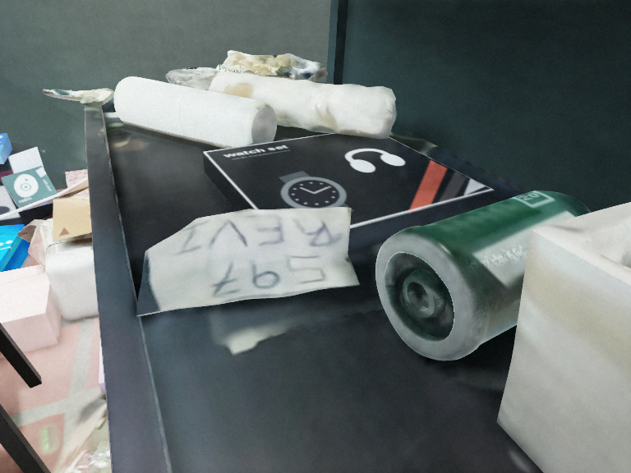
The distance from the camera to the white tube at (158, 107) comes out to 53.3 centimeters.
The distance from the camera to the handwritten paper note at (316, 240) comes out to 30.8 centimeters.
The distance from the camera to the spot at (129, 102) comes out to 55.2 centimeters.
The distance from the camera to the spot at (12, 8) comes out to 147.3 centimeters.
